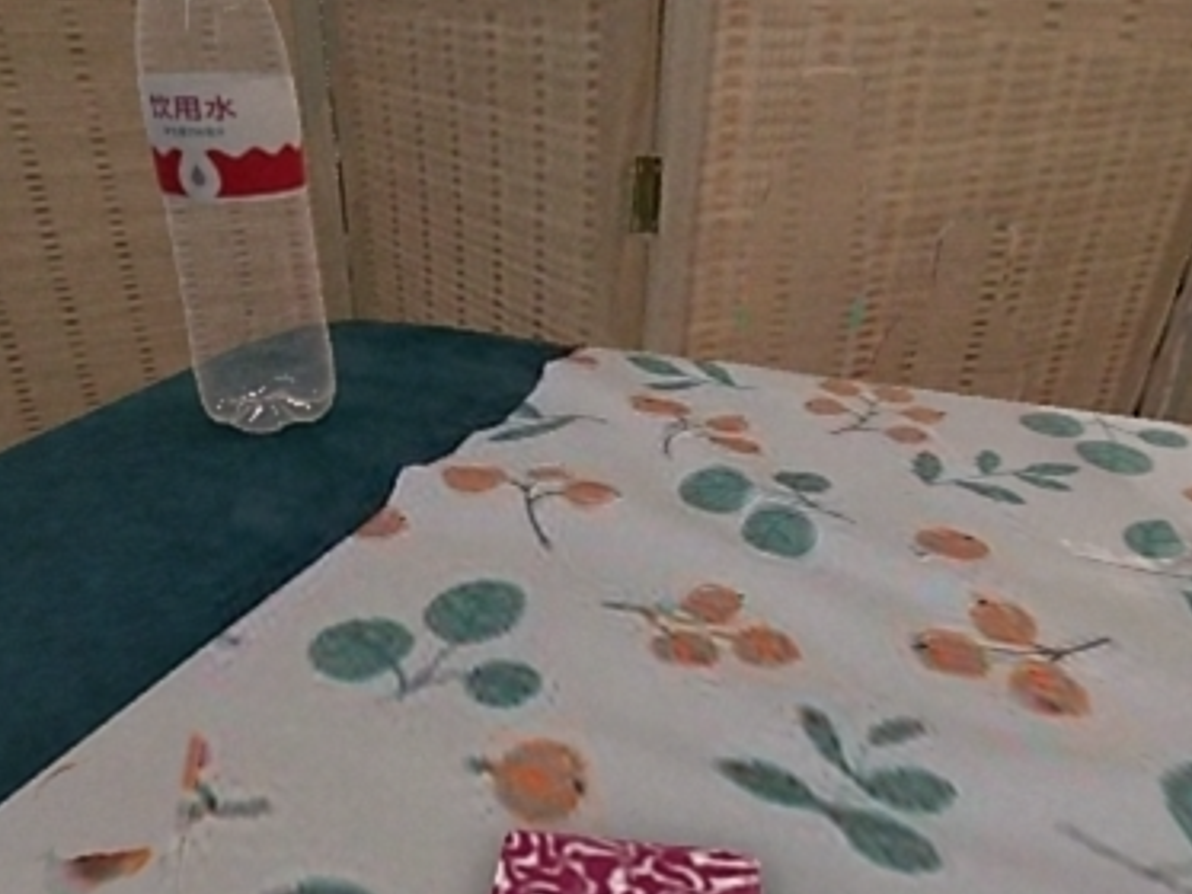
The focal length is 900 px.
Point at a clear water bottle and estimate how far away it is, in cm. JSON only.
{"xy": [231, 132], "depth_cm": 35.1}
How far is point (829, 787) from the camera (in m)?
0.229
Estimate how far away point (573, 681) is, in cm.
26.5
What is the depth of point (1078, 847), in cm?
21.3
